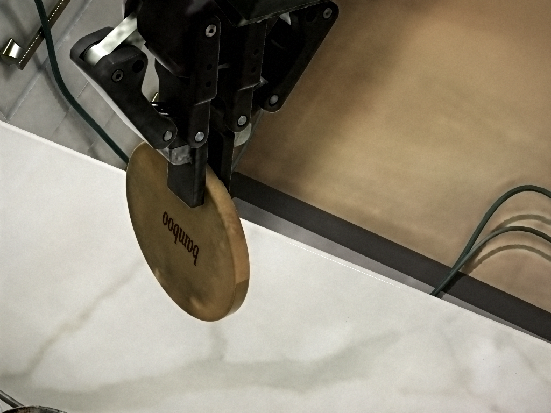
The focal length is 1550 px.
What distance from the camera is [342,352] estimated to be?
2.769 ft

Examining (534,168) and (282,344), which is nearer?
(282,344)

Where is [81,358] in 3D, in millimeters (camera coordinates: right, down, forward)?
(-110, 86, 880)

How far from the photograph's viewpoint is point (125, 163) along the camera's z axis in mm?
1794

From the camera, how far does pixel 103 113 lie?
171.0 centimetres

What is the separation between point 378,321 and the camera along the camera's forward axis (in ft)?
2.78

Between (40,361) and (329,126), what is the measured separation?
1.21m

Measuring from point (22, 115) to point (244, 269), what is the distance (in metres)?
0.89

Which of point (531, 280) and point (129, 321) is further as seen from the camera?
point (531, 280)

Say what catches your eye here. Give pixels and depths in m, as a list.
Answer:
- round wooden disc [205, 264]: 0.749 m

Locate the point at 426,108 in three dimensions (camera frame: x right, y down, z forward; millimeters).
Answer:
(199, -128, 2034)

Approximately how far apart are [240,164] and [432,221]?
279mm

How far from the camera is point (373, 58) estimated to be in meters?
2.09

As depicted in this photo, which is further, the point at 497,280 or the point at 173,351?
the point at 497,280

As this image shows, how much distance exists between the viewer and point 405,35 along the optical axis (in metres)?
2.10

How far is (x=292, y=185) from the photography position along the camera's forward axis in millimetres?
2024

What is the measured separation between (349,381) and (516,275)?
1.08m

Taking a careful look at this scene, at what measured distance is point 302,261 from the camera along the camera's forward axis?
2.880 feet
